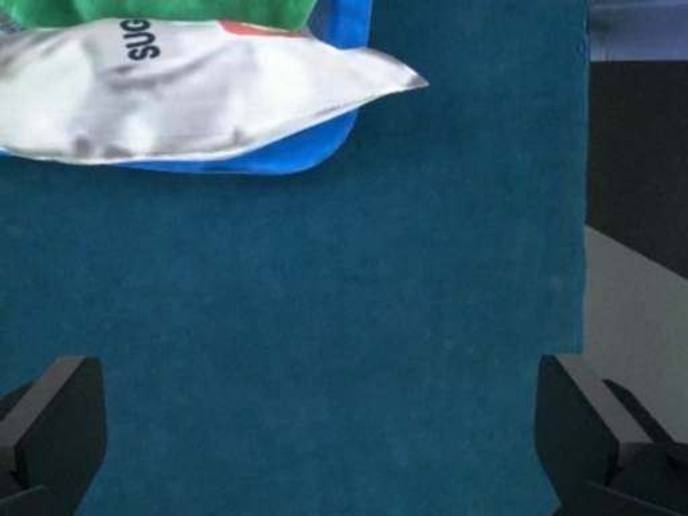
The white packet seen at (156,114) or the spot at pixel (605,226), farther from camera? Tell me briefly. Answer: My answer is the spot at pixel (605,226).
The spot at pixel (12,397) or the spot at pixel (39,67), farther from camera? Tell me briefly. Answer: My answer is the spot at pixel (39,67).
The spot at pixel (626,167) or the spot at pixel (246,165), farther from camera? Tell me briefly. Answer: My answer is the spot at pixel (626,167).
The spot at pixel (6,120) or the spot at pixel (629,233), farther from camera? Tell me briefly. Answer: My answer is the spot at pixel (629,233).
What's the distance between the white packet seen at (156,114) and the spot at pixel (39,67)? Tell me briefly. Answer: I get 57 mm.
